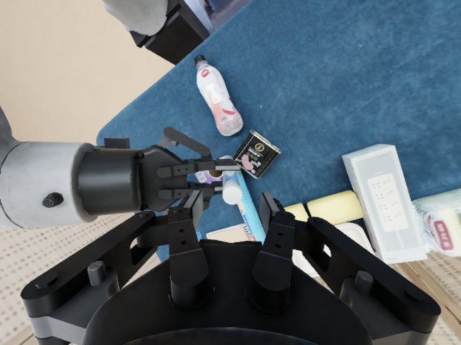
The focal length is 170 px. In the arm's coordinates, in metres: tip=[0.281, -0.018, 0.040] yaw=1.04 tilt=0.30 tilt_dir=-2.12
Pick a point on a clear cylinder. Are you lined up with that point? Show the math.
Clear cylinder: at (231, 178)
Spot straight below the gripper: (238, 193)
Offset right in the image ≈ -0.015 m
Offset up in the image ≈ 0.008 m
Image right, in the arm's axes = (cos(yaw), sin(yaw)) = (cos(1.04), sin(1.04)) = (0.506, 0.862)
Image up, in the arm's axes = (-sin(yaw), cos(yaw)) = (-0.862, 0.506)
Move = offset right * image right + offset up * image up = -0.015 * (0.506, 0.862) + 0.008 * (-0.862, 0.506) = (-0.014, -0.009) m
Target = tip + move = (0.281, -0.018) + (-0.014, -0.009) = (0.267, -0.027) m
Distance to move = sqrt((-0.014)^2 + (-0.009)^2) = 0.017 m
Lined up (within 0.02 m)? 0.017 < 0.02, so yes
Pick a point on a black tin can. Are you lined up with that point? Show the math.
Black tin can: at (256, 154)
Spot straight below the gripper: (238, 193)
Offset right in the image ≈ -0.029 m, ignoring height (the point only appears right of the landing spot because of the viewpoint)
Offset up in the image ≈ 0.000 m
Image right, in the arm's axes = (cos(yaw), sin(yaw)) = (cos(1.04), sin(1.04)) = (0.506, 0.862)
Image up, in the arm's axes = (-sin(yaw), cos(yaw)) = (-0.862, 0.506)
Move = offset right * image right + offset up * image up = -0.029 * (0.506, 0.862) + 0.000 * (-0.862, 0.506) = (-0.015, -0.025) m
Target = tip + move = (0.281, -0.018) + (-0.015, -0.025) = (0.266, -0.043) m
Distance to move = sqrt((-0.015)^2 + (-0.025)^2) = 0.029 m
Lined up (within 0.02 m)? 0.029 >= 0.02, so no
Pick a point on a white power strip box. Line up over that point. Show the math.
White power strip box: at (379, 177)
Spot straight below the gripper: (238, 193)
Offset right in the image ≈ 0.232 m
Offset up in the image ≈ -0.025 m, ignoring height (the point only appears above the landing spot because of the viewpoint)
Image right, in the arm's axes = (cos(yaw), sin(yaw)) = (cos(1.04), sin(1.04)) = (0.506, 0.862)
Image up, in the arm's axes = (-sin(yaw), cos(yaw)) = (-0.862, 0.506)
Move = offset right * image right + offset up * image up = 0.232 * (0.506, 0.862) + (-0.025) * (-0.862, 0.506) = (0.139, 0.187) m
Target = tip + move = (0.281, -0.018) + (0.139, 0.187) = (0.420, 0.169) m
Distance to move = sqrt(0.139^2 + 0.187^2) = 0.233 m
Lined up before moving (within 0.02 m)? 0.233 >= 0.02, so no
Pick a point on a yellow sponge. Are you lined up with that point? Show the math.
Yellow sponge: at (338, 209)
Spot straight below the gripper: (238, 193)
Offset right in the image ≈ 0.181 m
Offset up in the image ≈ -0.121 m
Image right, in the arm's axes = (cos(yaw), sin(yaw)) = (cos(1.04), sin(1.04)) = (0.506, 0.862)
Image up, in the arm's axes = (-sin(yaw), cos(yaw)) = (-0.862, 0.506)
Move = offset right * image right + offset up * image up = 0.181 * (0.506, 0.862) + (-0.121) * (-0.862, 0.506) = (0.196, 0.095) m
Target = tip + move = (0.281, -0.018) + (0.196, 0.095) = (0.477, 0.077) m
Distance to move = sqrt(0.196^2 + 0.095^2) = 0.218 m
Lined up (within 0.02 m)? 0.218 >= 0.02, so no
